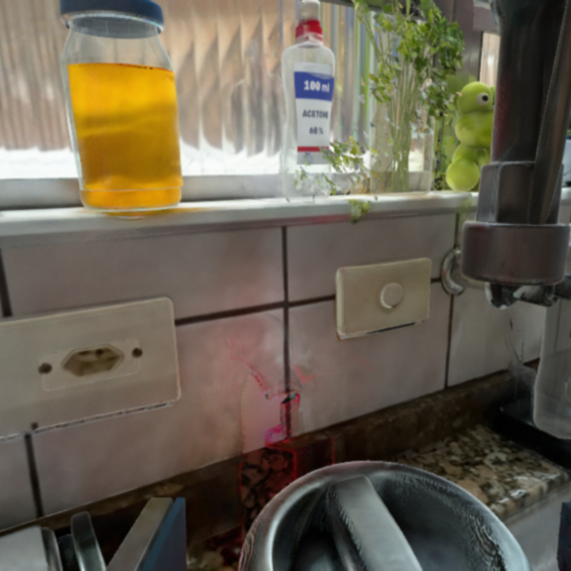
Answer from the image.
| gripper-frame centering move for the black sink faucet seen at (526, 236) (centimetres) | right: 8.3; up: 7.4 |
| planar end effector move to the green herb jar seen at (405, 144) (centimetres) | right: 7.5; up: 15.6 |
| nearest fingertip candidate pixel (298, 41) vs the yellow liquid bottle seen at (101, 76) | yellow liquid bottle seen at (101, 76) |
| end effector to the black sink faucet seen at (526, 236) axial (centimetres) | 10.3 |
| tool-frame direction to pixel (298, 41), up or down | up |
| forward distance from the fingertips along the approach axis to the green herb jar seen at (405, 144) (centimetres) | 34.3 |
